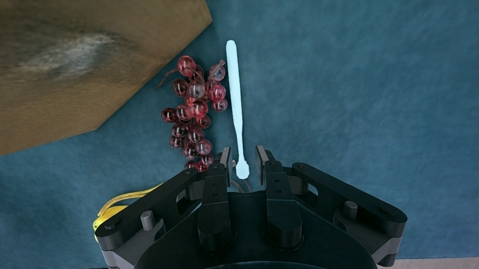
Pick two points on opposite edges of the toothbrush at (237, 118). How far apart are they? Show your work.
Actual size: about 18.9 cm
Edges: (230, 40), (243, 179)
Size in the image = sqrt((243 - 230)^2 + (179 - 40)^2) = 140 px
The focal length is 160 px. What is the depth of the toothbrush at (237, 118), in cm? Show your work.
Distance from the camera = focal length * actual size / size in the image = 160 * 18.9 / 140 = 21.6 cm
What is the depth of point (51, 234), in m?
0.288
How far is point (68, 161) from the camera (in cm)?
24.7
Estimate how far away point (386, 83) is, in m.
0.213
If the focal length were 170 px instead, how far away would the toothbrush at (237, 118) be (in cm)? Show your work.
Distance from the camera = focal length * actual size / size in the image = 170 * 18.9 / 140 = 22.9 cm
